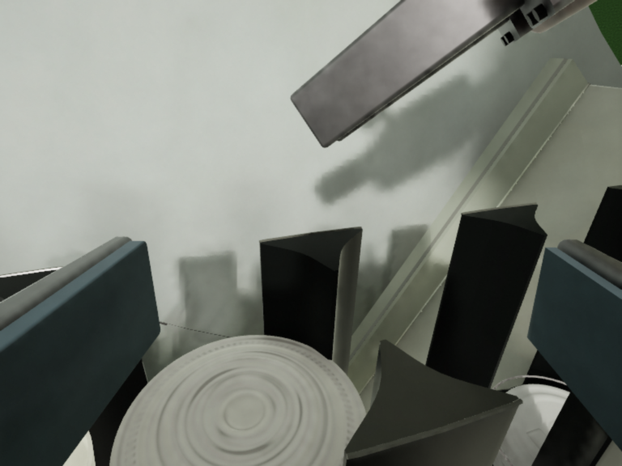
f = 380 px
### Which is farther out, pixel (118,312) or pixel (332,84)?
pixel (332,84)

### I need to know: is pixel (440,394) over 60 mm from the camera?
yes

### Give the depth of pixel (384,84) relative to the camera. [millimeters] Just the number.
127

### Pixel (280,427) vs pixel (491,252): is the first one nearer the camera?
yes

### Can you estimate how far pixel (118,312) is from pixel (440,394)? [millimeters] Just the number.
82

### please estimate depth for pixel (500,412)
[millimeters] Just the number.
98

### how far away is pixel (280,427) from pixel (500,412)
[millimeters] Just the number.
77

